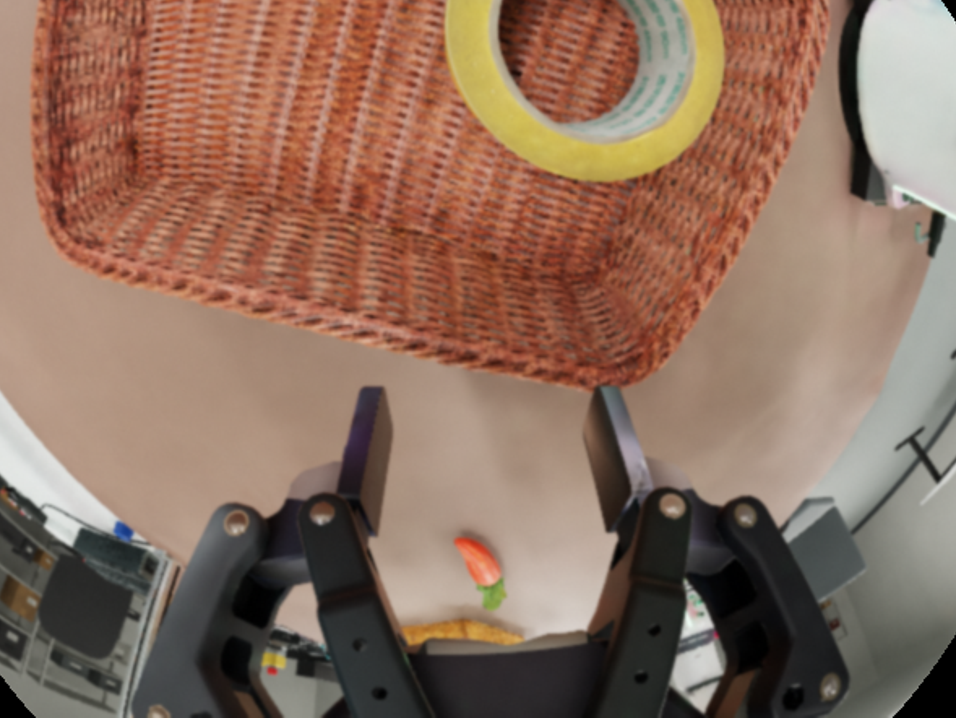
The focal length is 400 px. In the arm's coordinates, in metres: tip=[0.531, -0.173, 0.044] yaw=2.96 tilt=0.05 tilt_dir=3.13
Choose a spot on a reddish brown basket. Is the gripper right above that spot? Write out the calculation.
Reddish brown basket: pixel (344, 52)
Spot straight below the gripper: (468, 255)
Offset right in the picture ≈ -0.056 m
Offset up in the picture ≈ 0.105 m
Picture right, in the arm's axes = (cos(yaw), sin(yaw)) = (cos(2.96), sin(2.96)) = (-0.984, 0.181)
Picture up, in the arm's axes = (-sin(yaw), cos(yaw)) = (-0.181, -0.984)
Move = offset right × picture right + offset up × picture up = -0.056 × (-0.984, 0.181) + 0.105 × (-0.181, -0.984) = (0.036, -0.113) m
Goal = tip + move = (0.531, -0.173) + (0.036, -0.113) = (0.567, -0.286) m
Length of the move = √(0.036² + (-0.113)²) = 0.119 m
Lined up (within 0.02 m)? 0.119 ≥ 0.02, so no
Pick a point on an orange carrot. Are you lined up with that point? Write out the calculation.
Orange carrot: pixel (473, 553)
Spot straight below the gripper: (468, 255)
Offset right in the picture ≈ 0.005 m
Offset up in the picture ≈ -0.340 m
Picture right, in the arm's axes = (cos(yaw), sin(yaw)) = (cos(2.96), sin(2.96)) = (-0.984, 0.181)
Picture up, in the arm's axes = (-sin(yaw), cos(yaw)) = (-0.181, -0.984)
Move = offset right × picture right + offset up × picture up = 0.005 × (-0.984, 0.181) + (-0.340) × (-0.181, -0.984) = (0.057, 0.335) m
Goal = tip + move = (0.531, -0.173) + (0.057, 0.335) = (0.588, 0.162) m
Length of the move = √(0.057² + 0.335²) = 0.340 m
Lined up (within 0.02 m)? 0.340 ≥ 0.02, so no
